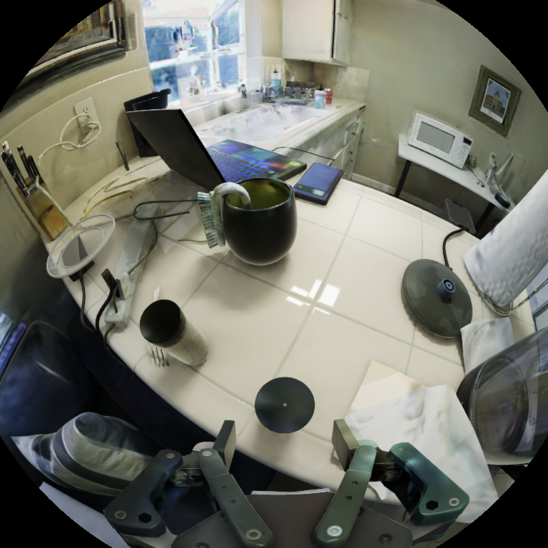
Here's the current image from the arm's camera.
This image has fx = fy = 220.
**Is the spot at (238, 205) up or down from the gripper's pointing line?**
up

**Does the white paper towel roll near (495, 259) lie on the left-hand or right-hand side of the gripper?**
right

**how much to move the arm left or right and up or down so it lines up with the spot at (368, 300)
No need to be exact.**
right: 13cm, up: 9cm

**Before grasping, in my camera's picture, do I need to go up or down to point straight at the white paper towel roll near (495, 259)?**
up

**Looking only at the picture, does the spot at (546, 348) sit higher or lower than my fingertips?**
higher

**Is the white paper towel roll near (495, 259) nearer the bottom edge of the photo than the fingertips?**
no

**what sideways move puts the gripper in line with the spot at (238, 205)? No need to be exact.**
left: 6cm

